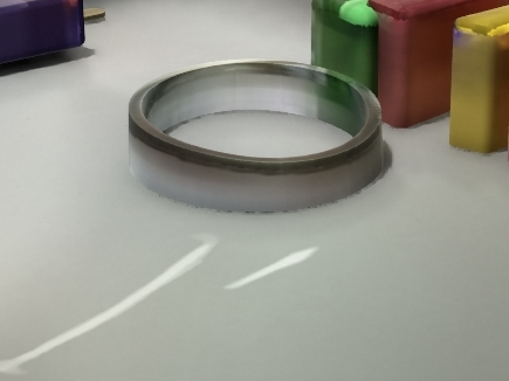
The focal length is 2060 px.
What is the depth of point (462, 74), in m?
0.644
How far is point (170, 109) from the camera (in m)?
0.670
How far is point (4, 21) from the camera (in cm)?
71.9
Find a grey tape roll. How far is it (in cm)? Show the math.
Pixel: (206, 92)
Edges: (129, 136), (382, 136)
Size in the image = 382 - 129 = 253 px
True size ≈ 7.7 cm
Distance = focal length × true size / size in the image = 2060 × 7.7 / 253 = 62.7 cm
